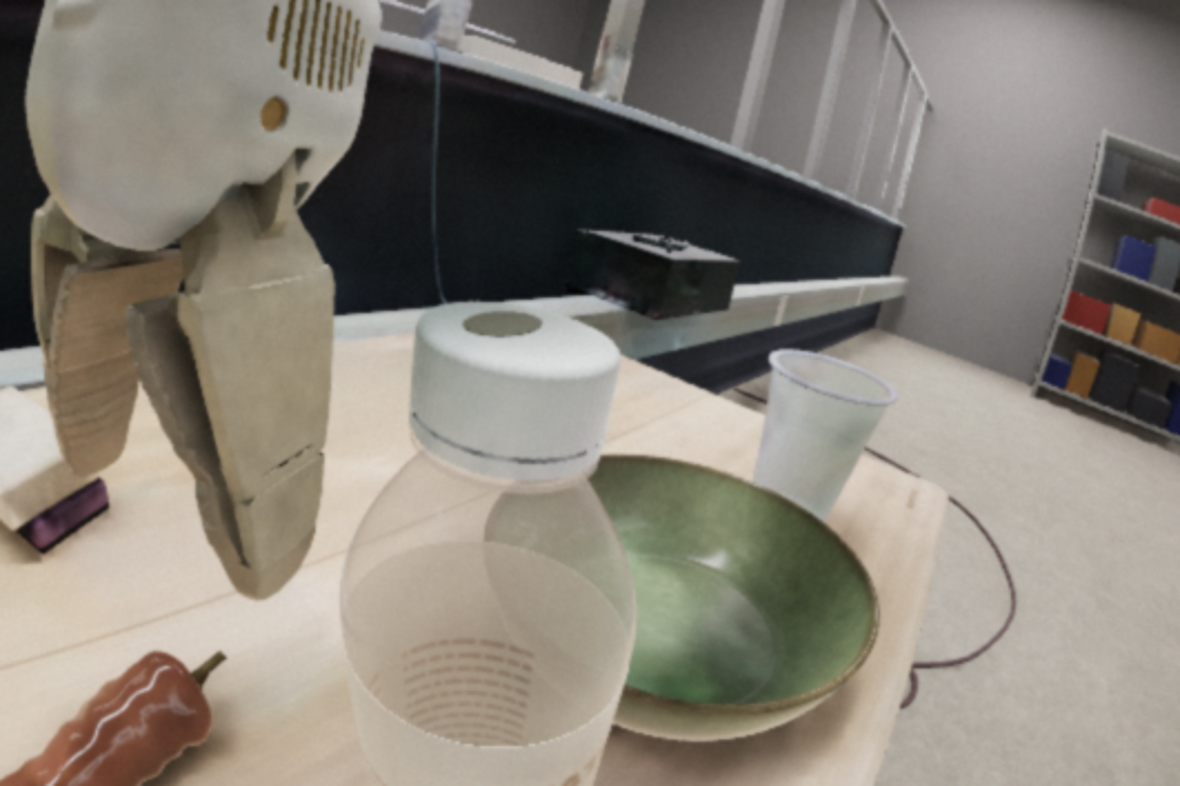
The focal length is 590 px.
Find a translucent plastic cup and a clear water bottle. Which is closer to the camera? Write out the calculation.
Translucent plastic cup: pixel (816, 429), depth ≈ 39.6 cm
Clear water bottle: pixel (507, 645), depth ≈ 7.5 cm
Depths: 7.5 < 39.6
Closer to the camera: clear water bottle
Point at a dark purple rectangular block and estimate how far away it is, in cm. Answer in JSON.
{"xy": [36, 536], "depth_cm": 17.4}
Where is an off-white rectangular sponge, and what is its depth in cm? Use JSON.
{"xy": [21, 431], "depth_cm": 19.5}
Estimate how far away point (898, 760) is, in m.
0.65
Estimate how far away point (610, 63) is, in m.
1.04
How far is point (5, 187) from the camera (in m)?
0.34
